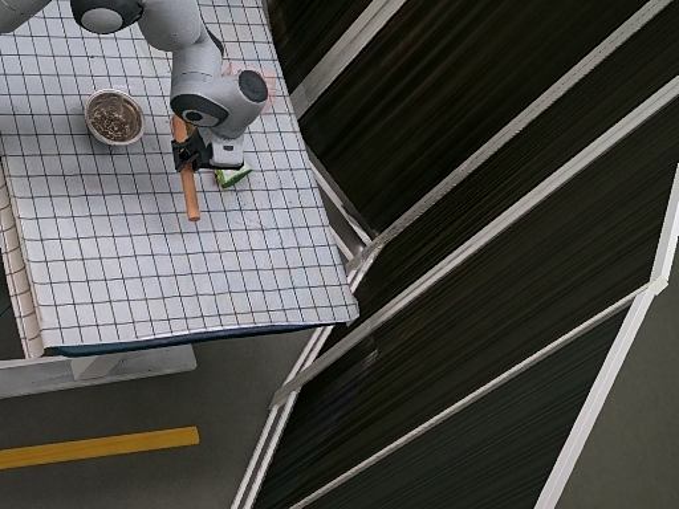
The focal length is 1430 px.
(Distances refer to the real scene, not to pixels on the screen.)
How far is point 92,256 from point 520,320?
0.886 m

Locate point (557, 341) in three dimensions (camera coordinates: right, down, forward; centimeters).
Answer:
(35.4, 14.1, 232.6)

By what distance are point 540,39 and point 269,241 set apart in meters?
0.782

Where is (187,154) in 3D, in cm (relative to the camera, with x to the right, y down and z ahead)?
(-30.9, -20.4, 291.8)

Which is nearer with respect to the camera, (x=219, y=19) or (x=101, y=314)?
(x=101, y=314)

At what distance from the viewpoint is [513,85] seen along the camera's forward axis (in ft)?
11.084

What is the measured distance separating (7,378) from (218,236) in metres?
0.750

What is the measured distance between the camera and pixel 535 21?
3252 mm

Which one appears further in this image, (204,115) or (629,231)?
(204,115)

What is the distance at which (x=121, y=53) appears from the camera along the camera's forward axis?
10.248 feet

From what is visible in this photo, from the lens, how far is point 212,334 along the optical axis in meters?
2.936

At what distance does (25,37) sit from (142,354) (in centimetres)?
95.4

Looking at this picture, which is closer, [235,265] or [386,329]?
[235,265]

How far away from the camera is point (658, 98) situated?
2.536 m

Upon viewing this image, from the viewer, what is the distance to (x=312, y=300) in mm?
3087

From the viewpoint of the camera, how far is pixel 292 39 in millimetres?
3973

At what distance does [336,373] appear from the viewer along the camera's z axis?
3422 mm
